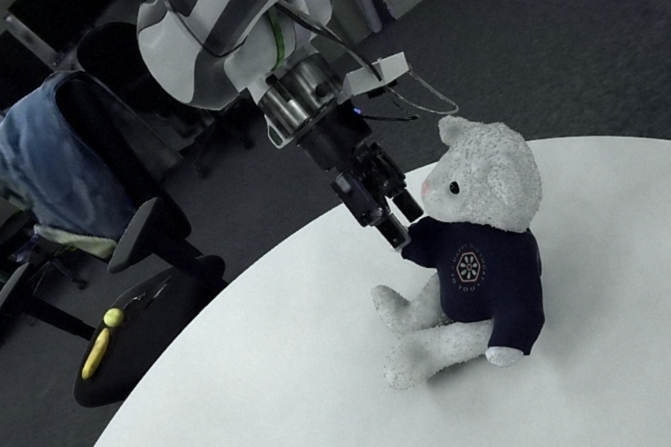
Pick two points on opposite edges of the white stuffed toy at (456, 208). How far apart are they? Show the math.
Physical size ≈ 26.1 cm
Endpoints: (456, 116), (458, 362)
Apparent size = sqrt((458 - 456)^2 + (362 - 116)^2) = 246 px
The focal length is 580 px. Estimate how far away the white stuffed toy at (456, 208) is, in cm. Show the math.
Depth = focal length * physical size / apparent size = 580 * 26.1 / 246 = 61.5 cm
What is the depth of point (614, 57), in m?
2.02
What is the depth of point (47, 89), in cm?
147.3
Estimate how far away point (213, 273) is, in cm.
157.1
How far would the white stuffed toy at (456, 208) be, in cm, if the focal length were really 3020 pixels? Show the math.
Depth = focal length * physical size / apparent size = 3020 * 26.1 / 246 = 320.4 cm
